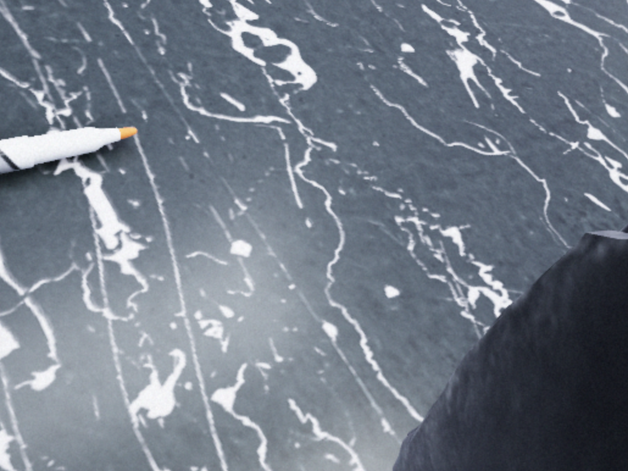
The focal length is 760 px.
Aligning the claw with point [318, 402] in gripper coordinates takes 3.3 centimeters right and 5.6 centimeters down.
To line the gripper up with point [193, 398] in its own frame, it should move 0.1 centimeters left and 5.2 centimeters down.
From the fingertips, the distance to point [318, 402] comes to 13.0 centimeters.
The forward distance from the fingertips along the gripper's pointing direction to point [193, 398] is 10.6 centimeters.
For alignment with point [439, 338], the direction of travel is right.
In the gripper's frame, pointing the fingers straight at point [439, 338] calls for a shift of 7.2 centimeters right and 4.7 centimeters down.
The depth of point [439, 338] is 22.7 centimeters.
